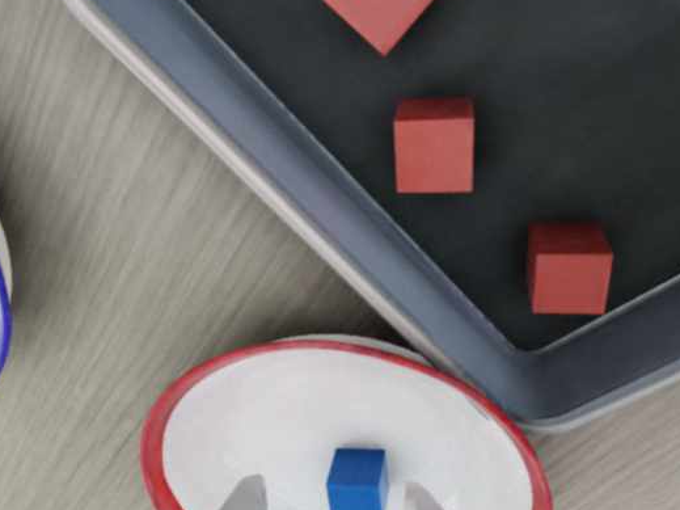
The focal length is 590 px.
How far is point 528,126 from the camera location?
0.516ft

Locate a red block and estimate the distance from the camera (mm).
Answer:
(440, 168), 148 mm

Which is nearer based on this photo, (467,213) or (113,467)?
(467,213)

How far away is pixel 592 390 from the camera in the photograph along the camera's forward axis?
0.173 metres

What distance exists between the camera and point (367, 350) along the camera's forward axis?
0.538 feet

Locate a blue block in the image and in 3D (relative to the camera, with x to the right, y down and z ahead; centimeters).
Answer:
(357,484), at (0.6, 8.2, 21.1)

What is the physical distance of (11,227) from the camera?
0.210 meters

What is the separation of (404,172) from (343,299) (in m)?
0.065

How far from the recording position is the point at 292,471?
9.40 inches

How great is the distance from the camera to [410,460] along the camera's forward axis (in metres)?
0.226

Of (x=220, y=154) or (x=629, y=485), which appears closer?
(x=220, y=154)

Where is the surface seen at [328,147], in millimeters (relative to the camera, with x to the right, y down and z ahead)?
(-3, -31, 170)

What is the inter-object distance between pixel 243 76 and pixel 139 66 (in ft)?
0.099

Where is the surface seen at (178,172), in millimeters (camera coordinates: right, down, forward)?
(-51, -26, 188)

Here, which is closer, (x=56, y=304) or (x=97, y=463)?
(x=56, y=304)

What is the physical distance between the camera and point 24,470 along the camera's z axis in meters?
0.284

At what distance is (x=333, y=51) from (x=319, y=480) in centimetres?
16.8

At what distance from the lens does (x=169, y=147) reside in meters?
0.184

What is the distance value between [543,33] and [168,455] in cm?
18.2
